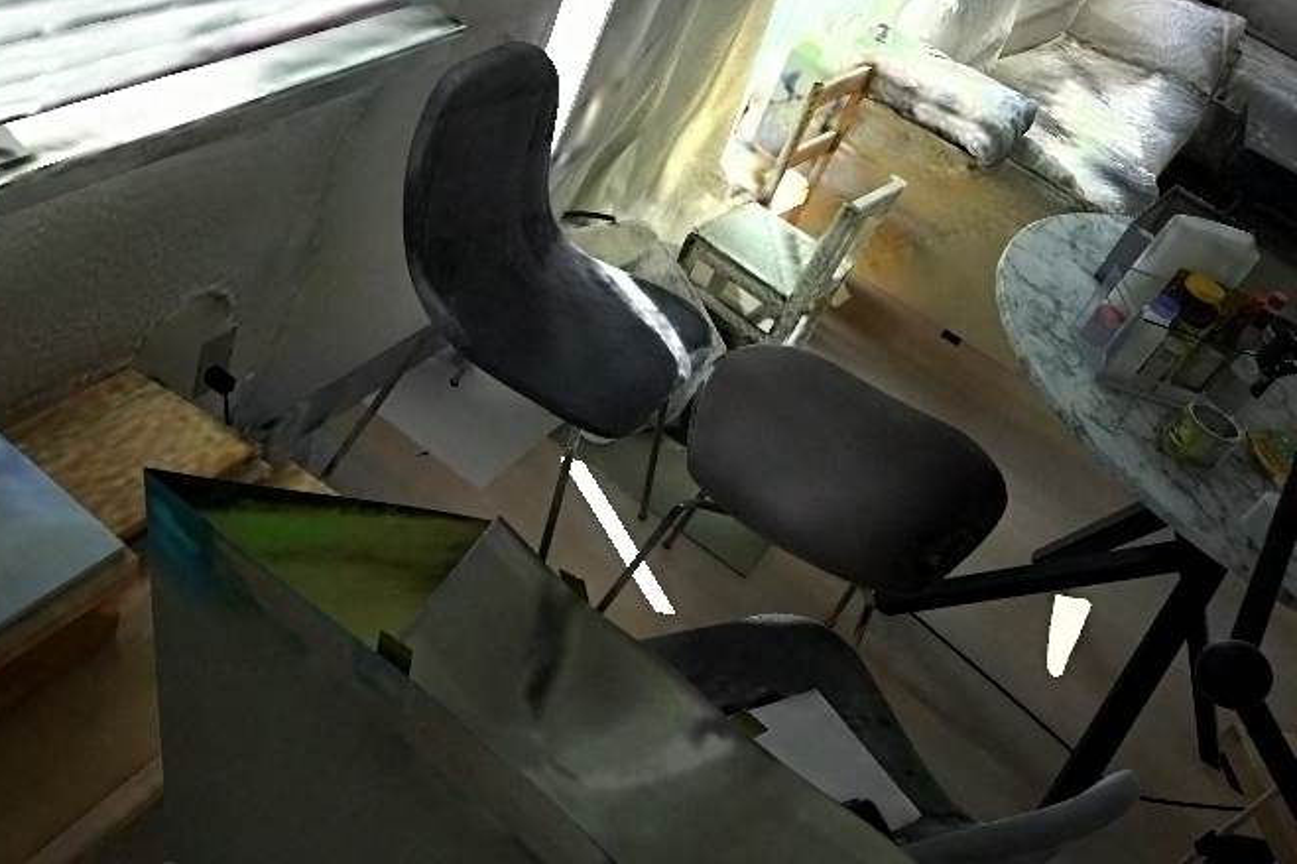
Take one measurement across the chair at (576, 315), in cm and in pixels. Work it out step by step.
Actual size ≈ 53.6 cm
Edge pixels: (405, 255), (704, 360)
Size in pixels = √((704 - 405)² + (360 - 255)²) = 317 px
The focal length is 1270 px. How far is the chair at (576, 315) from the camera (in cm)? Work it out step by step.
Depth = focal length · actual size / size in pixels = 1270 · 53.6 / 317 = 214.7 cm
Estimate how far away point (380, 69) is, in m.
1.817
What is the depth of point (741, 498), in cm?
178.9
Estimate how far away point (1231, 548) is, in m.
1.671
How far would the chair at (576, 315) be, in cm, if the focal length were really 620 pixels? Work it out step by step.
Depth = focal length · actual size / size in pixels = 620 · 53.6 / 317 = 104.8 cm
